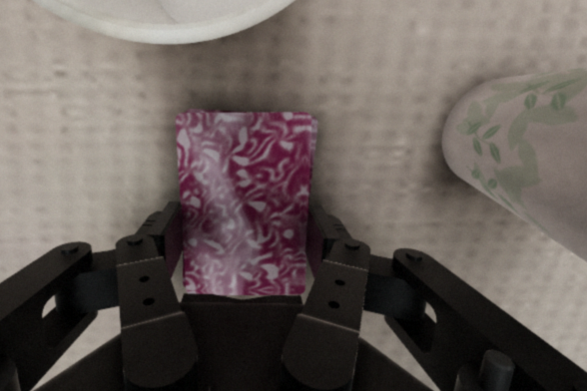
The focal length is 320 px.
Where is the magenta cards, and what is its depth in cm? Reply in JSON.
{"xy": [262, 248], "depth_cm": 14.8}
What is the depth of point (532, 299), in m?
0.173
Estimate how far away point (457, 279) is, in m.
0.091
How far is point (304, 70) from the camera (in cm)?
13.9
